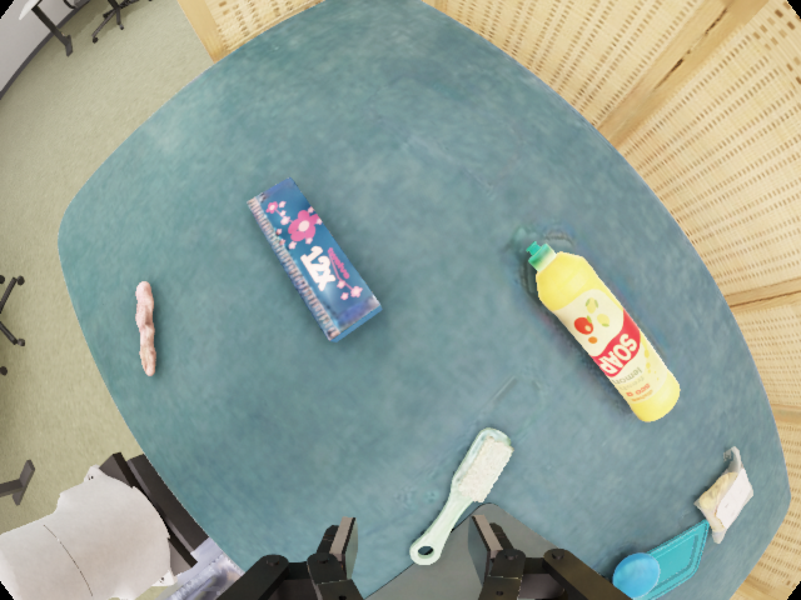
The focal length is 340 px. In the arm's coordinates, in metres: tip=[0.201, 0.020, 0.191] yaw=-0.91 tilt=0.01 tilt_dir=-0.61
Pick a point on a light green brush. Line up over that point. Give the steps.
Light green brush: at (487, 465)
Where the gripper would land: (405, 447)
Gap right in the picture ≈ 0.075 m
Gap up in the picture ≈ -0.016 m
Picture right, in the arm's axes = (cos(yaw), sin(yaw)) = (cos(-0.91), sin(-0.91)) = (0.614, -0.790)
Picture up, in the arm's axes = (-sin(yaw), cos(yaw)) = (0.790, 0.614)
Move = gap right × picture right + gap up × picture up = 0.075 × (0.614, -0.790) + (-0.016) × (0.790, 0.614) = (0.033, -0.069) m
Goal = tip + move = (0.201, 0.020) + (0.033, -0.069) = (0.234, -0.049) m
Distance to move = √(0.033² + (-0.069)²) = 0.076 m
Already lined up (within 0.02 m)? 0.076 ≥ 0.02, so no
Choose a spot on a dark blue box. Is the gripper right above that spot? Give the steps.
Dark blue box: at (323, 286)
Where the gripper would land: (405, 447)
Gap right in the picture ≈ -0.071 m
Gap up in the picture ≈ 0.149 m
Picture right, in the arm's axes = (cos(yaw), sin(yaw)) = (cos(-0.91), sin(-0.91)) = (0.614, -0.790)
Picture up, in the arm's axes = (-sin(yaw), cos(yaw)) = (0.790, 0.614)
Move = gap right × picture right + gap up × picture up = -0.071 × (0.614, -0.790) + 0.149 × (0.790, 0.614) = (0.074, 0.148) m
Goal = tip + move = (0.201, 0.020) + (0.074, 0.148) = (0.275, 0.168) m
Distance to move = √(0.074² + 0.148²) = 0.165 m
Lined up (within 0.02 m)? 0.165 ≥ 0.02, so no
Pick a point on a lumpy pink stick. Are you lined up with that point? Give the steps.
Lumpy pink stick: at (147, 338)
Where the gripper would land: (405, 447)
Gap right in the picture ≈ -0.282 m
Gap up in the picture ≈ 0.098 m
Picture right, in the arm's axes = (cos(yaw), sin(yaw)) = (cos(-0.91), sin(-0.91)) = (0.614, -0.790)
Picture up, in the arm's axes = (-sin(yaw), cos(yaw)) = (0.790, 0.614)
Move = gap right × picture right + gap up × picture up = -0.282 × (0.614, -0.790) + 0.098 × (0.790, 0.614) = (-0.096, 0.283) m
Goal = tip + move = (0.201, 0.020) + (-0.096, 0.283) = (0.105, 0.303) m
Distance to move = √((-0.096)² + 0.283²) = 0.299 m
Lined up (within 0.02 m)? 0.299 ≥ 0.02, so no
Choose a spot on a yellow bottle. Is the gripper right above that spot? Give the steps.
Yellow bottle: at (587, 319)
Where the gripper would land: (405, 447)
Gap right in the picture ≈ 0.161 m
Gap up in the picture ≈ 0.118 m
Picture right, in the arm's axes = (cos(yaw), sin(yaw)) = (cos(-0.91), sin(-0.91)) = (0.614, -0.790)
Picture up, in the arm's axes = (-sin(yaw), cos(yaw)) = (0.790, 0.614)
Move = gap right × picture right + gap up × picture up = 0.161 × (0.614, -0.790) + 0.118 × (0.790, 0.614) = (0.192, -0.055) m
Goal = tip + move = (0.201, 0.020) + (0.192, -0.055) = (0.393, -0.035) m
Distance to move = √(0.192² + (-0.055)²) = 0.200 m
Lined up (within 0.02 m)? 0.200 ≥ 0.02, so no
